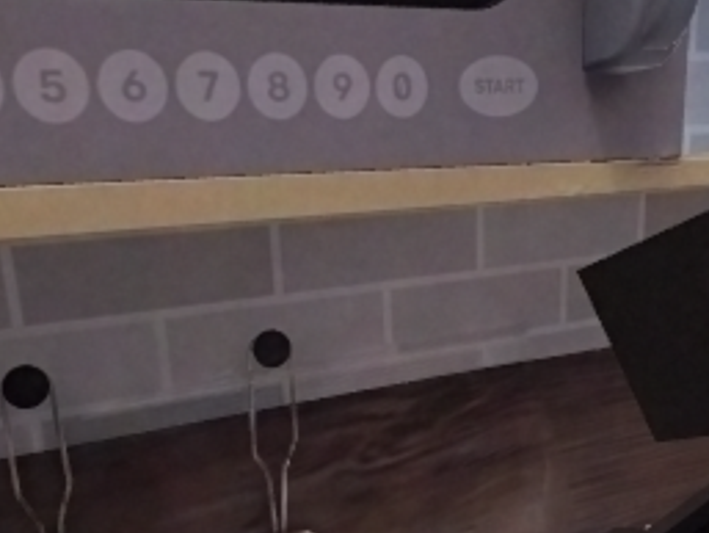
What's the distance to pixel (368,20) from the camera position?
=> ~0.175 m.
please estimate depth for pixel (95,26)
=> ~0.149 m.
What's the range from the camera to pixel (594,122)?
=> ~0.207 m.
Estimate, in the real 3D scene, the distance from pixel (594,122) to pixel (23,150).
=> ~0.148 m.
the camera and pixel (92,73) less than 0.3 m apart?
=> Yes.
